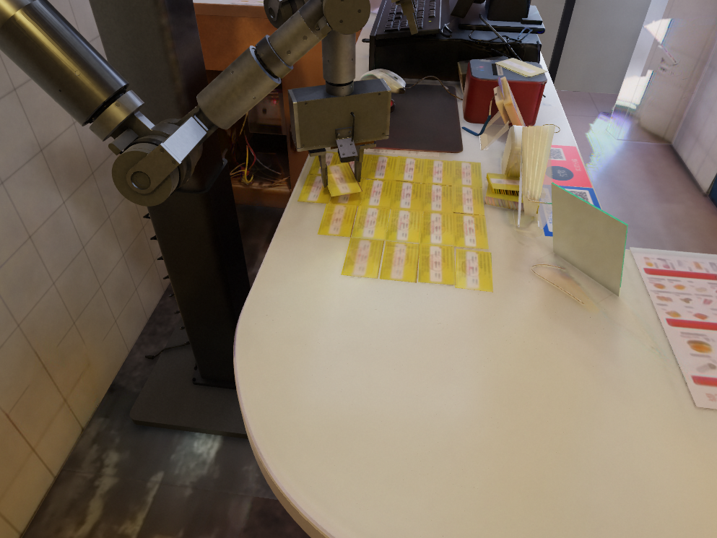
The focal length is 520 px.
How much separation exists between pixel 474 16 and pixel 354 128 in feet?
2.459

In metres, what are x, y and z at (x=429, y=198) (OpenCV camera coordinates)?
(0.126, -0.125, 0.911)

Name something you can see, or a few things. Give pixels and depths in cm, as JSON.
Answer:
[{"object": "yellow rectangle", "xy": [339, 185], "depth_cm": 88.8}, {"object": "sign stand", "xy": [576, 223], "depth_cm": 68.8}, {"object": "yellow coupon", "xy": [404, 224], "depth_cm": 85.2}]

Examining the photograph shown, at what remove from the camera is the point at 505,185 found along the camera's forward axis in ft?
2.944

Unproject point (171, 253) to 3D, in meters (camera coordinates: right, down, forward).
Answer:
(-0.461, -0.038, 1.276)

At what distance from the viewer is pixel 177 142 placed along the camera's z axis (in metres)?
0.653

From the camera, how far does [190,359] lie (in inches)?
66.16

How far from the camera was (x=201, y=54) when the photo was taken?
107.2 centimetres

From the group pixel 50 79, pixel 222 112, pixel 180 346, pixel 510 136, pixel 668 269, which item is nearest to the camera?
pixel 50 79

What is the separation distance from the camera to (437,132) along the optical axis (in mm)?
1101

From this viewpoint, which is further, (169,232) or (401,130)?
(169,232)

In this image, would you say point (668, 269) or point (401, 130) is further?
point (401, 130)

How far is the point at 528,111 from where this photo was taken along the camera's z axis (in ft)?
3.626

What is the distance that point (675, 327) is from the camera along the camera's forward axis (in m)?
0.681

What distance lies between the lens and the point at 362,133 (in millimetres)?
819

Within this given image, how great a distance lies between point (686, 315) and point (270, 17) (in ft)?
3.486

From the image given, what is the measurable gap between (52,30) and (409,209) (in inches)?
21.78

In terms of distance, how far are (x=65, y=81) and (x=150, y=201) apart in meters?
0.167
